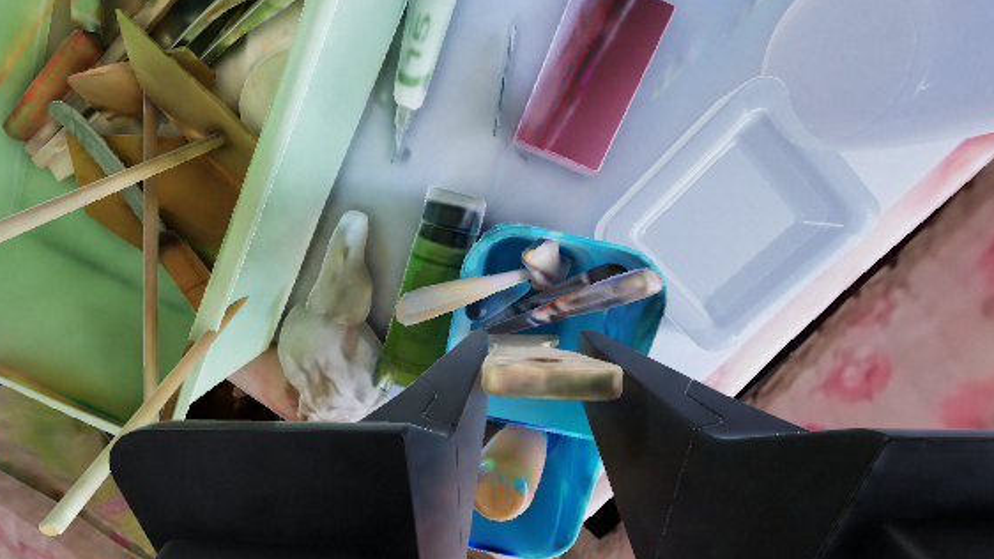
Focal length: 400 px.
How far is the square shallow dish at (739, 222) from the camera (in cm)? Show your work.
Actual size ≈ 12.0 cm
Edges: (674, 143), (797, 292)
Size in pixels = √((797 - 674)² + (292 - 143)²) = 193 px
Depth = focal length × actual size / size in pixels = 400 × 12.0 / 193 = 24.9 cm
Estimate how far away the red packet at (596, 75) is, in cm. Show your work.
Actual size ≈ 5.5 cm
Edges: (547, 53), (636, 93)
Size in pixels = √((636 - 547)² + (93 - 53)²) = 98 px
Depth = focal length × actual size / size in pixels = 400 × 5.5 / 98 = 22.4 cm
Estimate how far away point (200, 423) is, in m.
0.04
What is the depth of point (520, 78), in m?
0.25
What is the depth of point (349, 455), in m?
0.04
